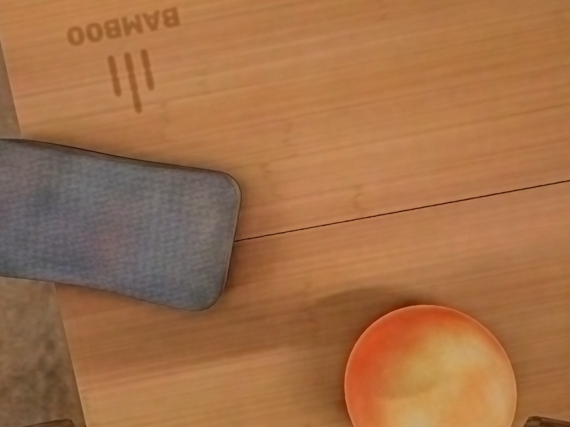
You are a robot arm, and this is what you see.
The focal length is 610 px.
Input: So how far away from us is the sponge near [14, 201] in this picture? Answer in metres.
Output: 0.262 metres
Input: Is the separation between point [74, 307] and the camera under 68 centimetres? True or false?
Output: True
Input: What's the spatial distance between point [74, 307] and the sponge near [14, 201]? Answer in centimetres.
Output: 6.3 centimetres
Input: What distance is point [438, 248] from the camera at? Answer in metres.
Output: 0.296 metres
